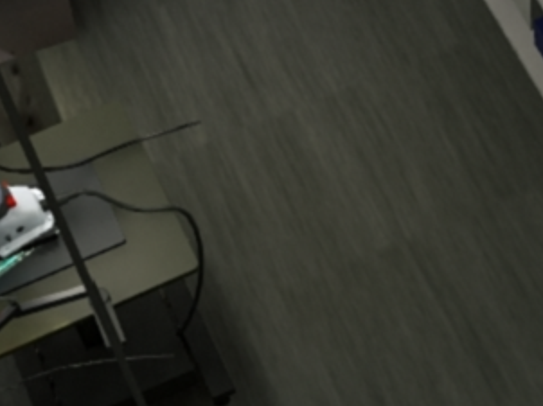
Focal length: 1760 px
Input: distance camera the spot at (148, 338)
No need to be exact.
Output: 5.1 m
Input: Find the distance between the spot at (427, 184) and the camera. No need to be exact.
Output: 5.4 m
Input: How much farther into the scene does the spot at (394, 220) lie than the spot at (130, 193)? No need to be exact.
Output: 0.7 m
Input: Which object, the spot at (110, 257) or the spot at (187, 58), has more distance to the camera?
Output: the spot at (187, 58)
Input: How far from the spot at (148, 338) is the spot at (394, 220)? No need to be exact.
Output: 0.9 m
